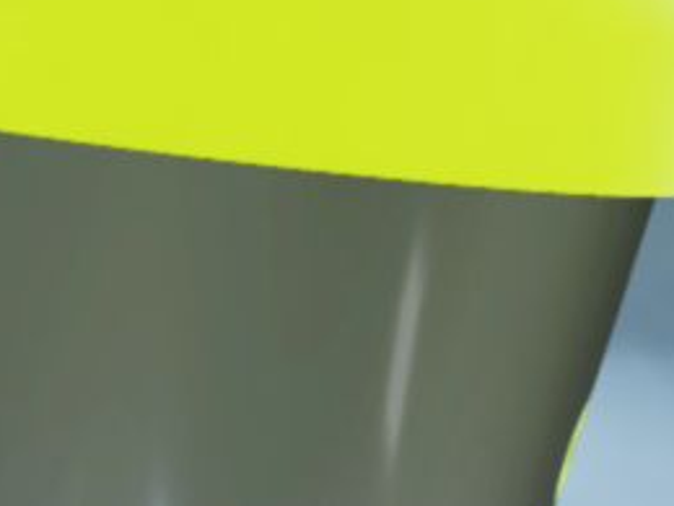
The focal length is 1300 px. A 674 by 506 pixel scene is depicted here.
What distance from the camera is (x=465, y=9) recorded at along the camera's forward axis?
3.38 inches

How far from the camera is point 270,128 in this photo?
0.083 m

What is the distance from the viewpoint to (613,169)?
96 millimetres

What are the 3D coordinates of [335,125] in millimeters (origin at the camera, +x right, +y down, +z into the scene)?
(0, -8, 84)

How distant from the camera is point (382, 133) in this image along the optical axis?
8.5cm

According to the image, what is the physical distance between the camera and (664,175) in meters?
0.102

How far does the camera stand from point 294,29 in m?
0.083

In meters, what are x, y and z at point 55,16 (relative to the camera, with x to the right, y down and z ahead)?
(-0.018, -0.015, 0.083)

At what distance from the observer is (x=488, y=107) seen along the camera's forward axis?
8.8cm

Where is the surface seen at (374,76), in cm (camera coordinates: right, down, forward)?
(0.2, -1.1, 8.4)

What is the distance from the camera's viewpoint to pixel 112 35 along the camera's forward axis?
0.270ft

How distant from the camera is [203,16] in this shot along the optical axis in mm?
82
